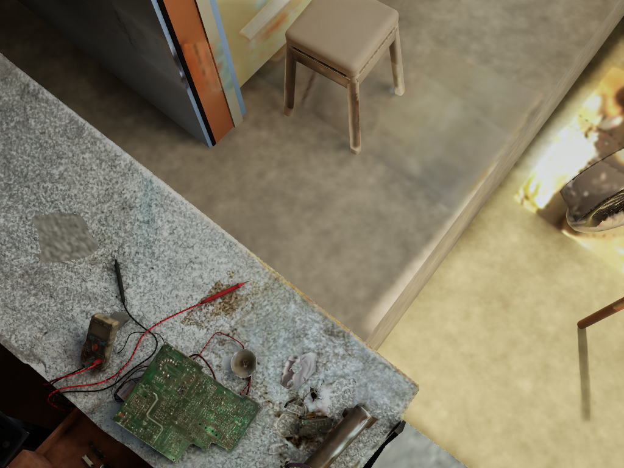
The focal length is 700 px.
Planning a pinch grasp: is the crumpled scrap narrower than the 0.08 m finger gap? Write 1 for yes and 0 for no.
1
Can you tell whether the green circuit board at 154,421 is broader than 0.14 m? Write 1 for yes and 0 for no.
1
